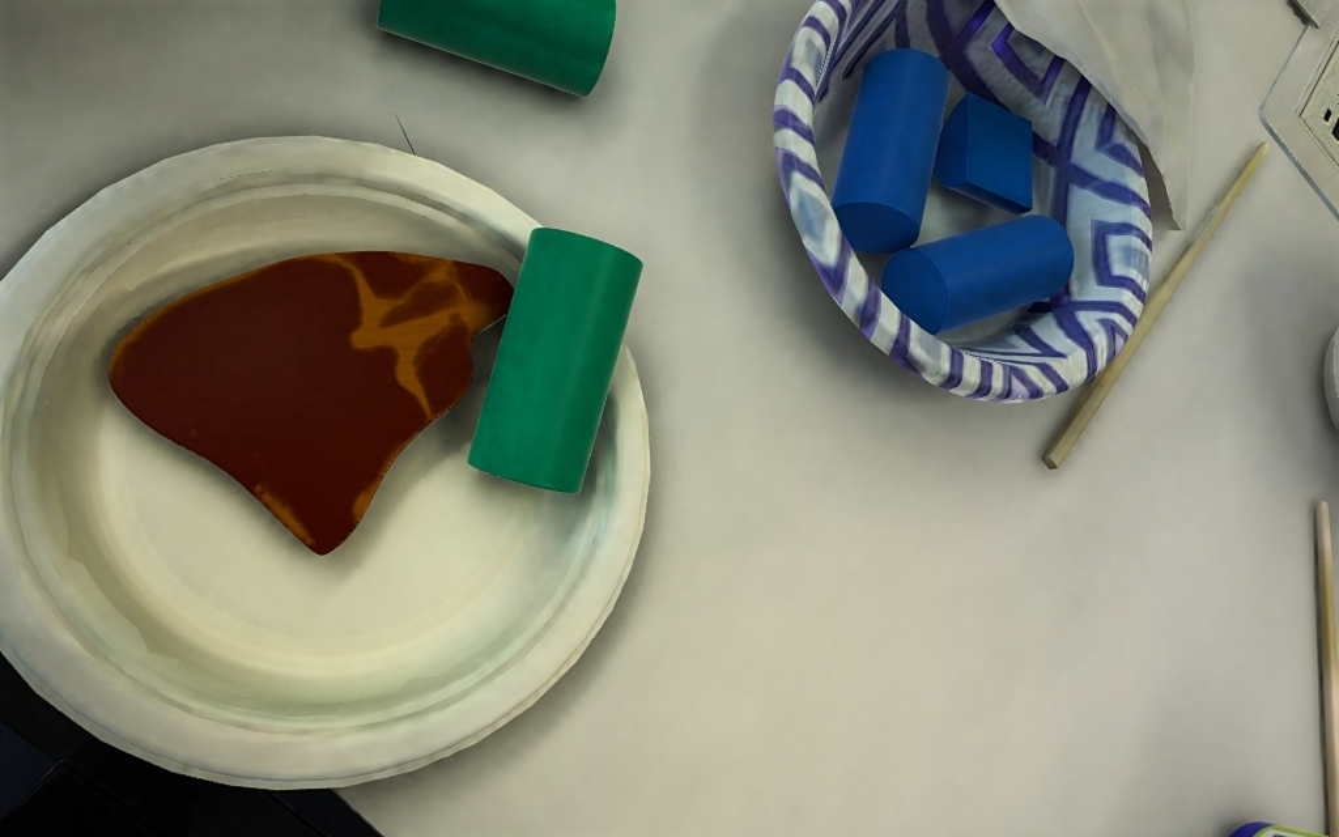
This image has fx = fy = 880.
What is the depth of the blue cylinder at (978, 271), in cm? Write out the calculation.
Real span ≈ 2.9 cm
Edge pixels: (965, 232), (993, 316)
Span in the image = sqrt((993 - 965)^2 + (316 - 232)^2) = 89 px
Depth = focal length * real span / span in the image = 880 * 2.9 / 89 = 28.7 cm
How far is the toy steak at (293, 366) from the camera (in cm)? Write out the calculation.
Real span ≈ 6.3 cm
Edge pixels: (218, 466), (381, 251)
Span in the image = sqrt((381 - 218)^2 + (466 - 251)^2) = 270 px
Depth = focal length * real span / span in the image = 880 * 6.3 / 270 = 20.5 cm
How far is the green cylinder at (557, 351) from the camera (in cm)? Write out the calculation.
Real span ≈ 6.0 cm
Edge pixels: (521, 482), (590, 236)
Span in the image = sqrt((590 - 521)^2 + (482 - 236)^2) = 255 px
Depth = focal length * real span / span in the image = 880 * 6.0 / 255 = 20.7 cm
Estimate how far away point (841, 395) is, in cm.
28.4
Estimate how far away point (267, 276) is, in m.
0.205
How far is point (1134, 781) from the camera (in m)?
0.303
